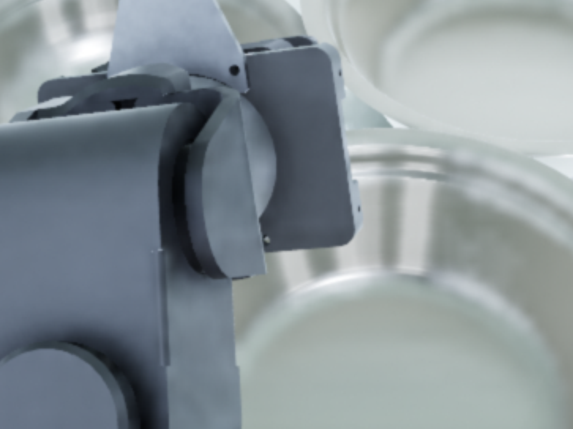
Prompt: Give me the direct distance from the spot at <314, 13> to the spot at <155, 185>. Measure in inches.
Response: 17.7 inches

Prompt: depth of the spot at <155, 185>
Measure in inches.
Response: 15.1 inches

Prompt: Answer this for the image: the spot at <509, 295> closer to the camera than the spot at <305, 131>?
Response: No

Prompt: Of the spot at <314, 13> and the spot at <201, 117>, is the latter farther from the camera?
Response: No

Prompt: How far from the camera would you say the spot at <144, 368> is in inches?
Response: 14.9 inches

Prompt: The spot at <311, 407> is less than 50 inches from camera, true?
Response: Yes

Prompt: Let me check the distance from the spot at <144, 368> to the spot at <509, 295>. Measure in inches.
Response: 16.0 inches

Prompt: How far do you reckon the spot at <201, 117> is from the spot at <305, 131> in inches?
Response: 2.7 inches

